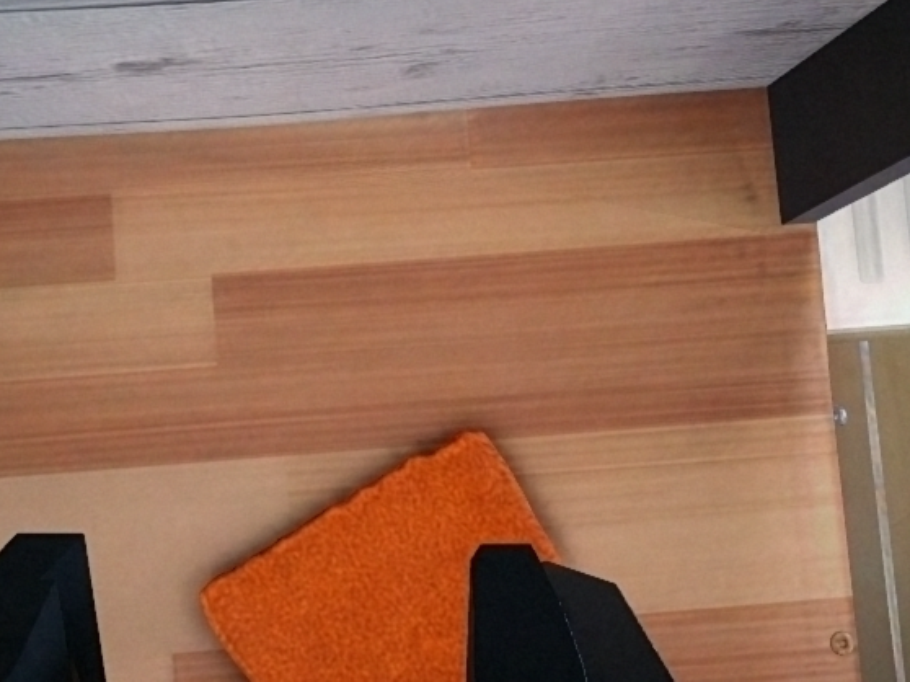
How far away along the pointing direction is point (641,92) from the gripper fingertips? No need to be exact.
28 centimeters
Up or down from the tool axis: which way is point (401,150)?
down
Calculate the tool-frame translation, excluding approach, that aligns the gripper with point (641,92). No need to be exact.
9 centimeters to the right, 3 centimeters down
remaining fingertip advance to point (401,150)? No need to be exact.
28 centimeters
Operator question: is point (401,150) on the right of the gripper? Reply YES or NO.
YES
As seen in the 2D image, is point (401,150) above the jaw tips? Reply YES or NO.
YES
